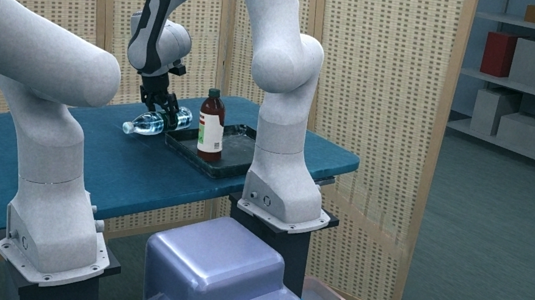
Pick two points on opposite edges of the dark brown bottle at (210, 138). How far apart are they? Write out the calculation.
Real size ~ 17.4 cm
Opposite edges: (209, 161), (213, 97)
Size in pixels = sqrt((213 - 209)**2 + (161 - 97)**2) = 64 px
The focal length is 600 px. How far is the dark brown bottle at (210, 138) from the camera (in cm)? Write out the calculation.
Distance from the camera = focal length * real size / size in pixels = 600 * 17.4 / 64 = 163.1 cm
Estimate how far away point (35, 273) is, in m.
0.999
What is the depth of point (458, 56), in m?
1.837
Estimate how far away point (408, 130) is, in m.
1.991
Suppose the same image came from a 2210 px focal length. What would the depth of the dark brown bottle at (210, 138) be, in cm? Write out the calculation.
Distance from the camera = focal length * real size / size in pixels = 2210 * 17.4 / 64 = 600.8 cm
